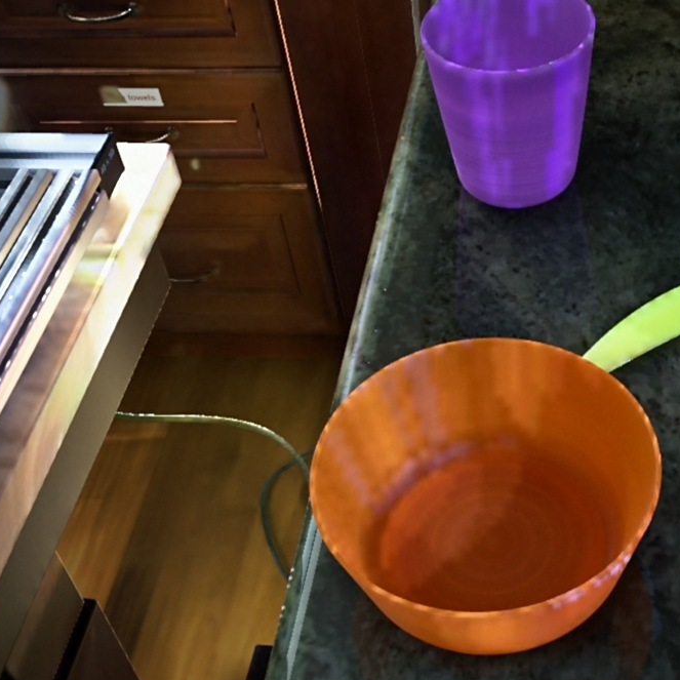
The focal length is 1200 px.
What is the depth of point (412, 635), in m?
0.408
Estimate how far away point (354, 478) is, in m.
0.437
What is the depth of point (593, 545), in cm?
43.5
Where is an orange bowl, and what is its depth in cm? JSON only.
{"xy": [509, 438], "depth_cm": 46.7}
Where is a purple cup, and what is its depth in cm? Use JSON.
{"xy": [502, 65], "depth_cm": 57.8}
